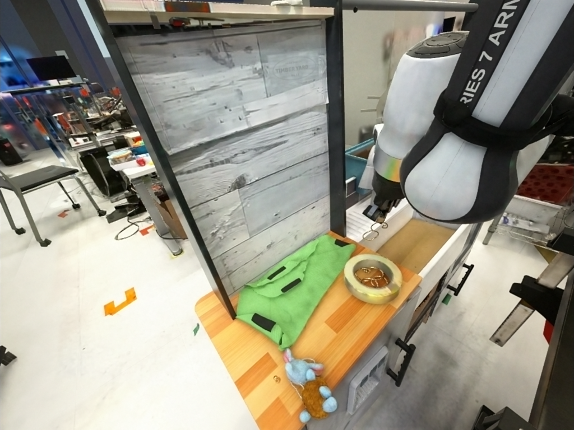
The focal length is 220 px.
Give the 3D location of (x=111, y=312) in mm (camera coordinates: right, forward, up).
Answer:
(-933, 1183, -519)

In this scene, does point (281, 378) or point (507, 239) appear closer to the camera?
point (281, 378)

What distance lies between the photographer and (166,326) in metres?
1.081

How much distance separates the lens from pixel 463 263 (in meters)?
0.971

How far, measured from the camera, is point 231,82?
0.319 meters

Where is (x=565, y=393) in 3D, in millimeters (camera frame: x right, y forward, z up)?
(227, 181, -146)

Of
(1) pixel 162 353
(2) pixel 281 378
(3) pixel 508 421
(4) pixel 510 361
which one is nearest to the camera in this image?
(3) pixel 508 421

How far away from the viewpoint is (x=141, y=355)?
975 mm

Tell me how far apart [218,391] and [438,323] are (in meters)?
0.930

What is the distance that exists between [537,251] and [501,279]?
0.345 meters

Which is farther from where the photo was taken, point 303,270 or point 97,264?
point 97,264

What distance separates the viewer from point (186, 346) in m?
0.988

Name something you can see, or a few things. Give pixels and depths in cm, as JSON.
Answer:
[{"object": "green cloth", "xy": [315, 272], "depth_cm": 50.2}]

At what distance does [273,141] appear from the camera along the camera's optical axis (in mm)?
404

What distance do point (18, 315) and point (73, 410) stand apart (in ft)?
2.696

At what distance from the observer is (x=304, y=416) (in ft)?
0.959

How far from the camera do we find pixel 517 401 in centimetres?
71.8

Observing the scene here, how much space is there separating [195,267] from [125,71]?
52.38 inches
